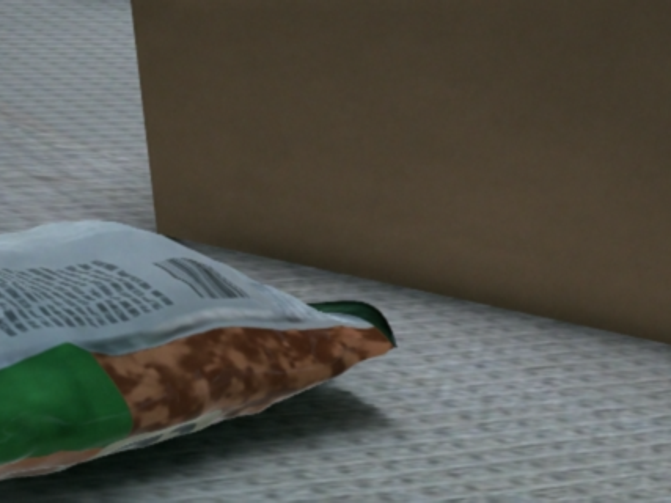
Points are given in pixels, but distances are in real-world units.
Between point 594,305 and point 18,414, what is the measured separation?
0.713 ft

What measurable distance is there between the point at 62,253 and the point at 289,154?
142 mm

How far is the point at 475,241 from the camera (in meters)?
0.684

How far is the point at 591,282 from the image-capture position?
0.676 metres

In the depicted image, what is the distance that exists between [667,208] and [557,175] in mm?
29

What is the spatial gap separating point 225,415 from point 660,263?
6.28 inches

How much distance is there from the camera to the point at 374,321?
59.0 cm

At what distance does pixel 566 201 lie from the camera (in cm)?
67.2

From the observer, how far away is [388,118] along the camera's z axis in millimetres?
682

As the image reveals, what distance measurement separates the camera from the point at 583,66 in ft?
2.166

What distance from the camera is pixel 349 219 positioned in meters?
0.694

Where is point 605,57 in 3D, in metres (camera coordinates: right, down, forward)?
(0.067, -0.048, 0.658)

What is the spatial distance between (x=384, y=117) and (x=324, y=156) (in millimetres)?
21

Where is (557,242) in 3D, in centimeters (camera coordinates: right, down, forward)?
(5.7, -0.2, 67.6)

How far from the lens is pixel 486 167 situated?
677 mm

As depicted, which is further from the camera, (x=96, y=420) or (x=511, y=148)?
(x=511, y=148)

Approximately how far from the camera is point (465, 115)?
2.213 ft

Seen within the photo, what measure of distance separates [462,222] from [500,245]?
0.46 inches

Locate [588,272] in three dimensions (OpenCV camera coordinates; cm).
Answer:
(6.5, 0.5, 67.6)

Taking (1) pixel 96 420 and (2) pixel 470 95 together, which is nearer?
(1) pixel 96 420

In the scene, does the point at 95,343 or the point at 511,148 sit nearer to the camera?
the point at 95,343
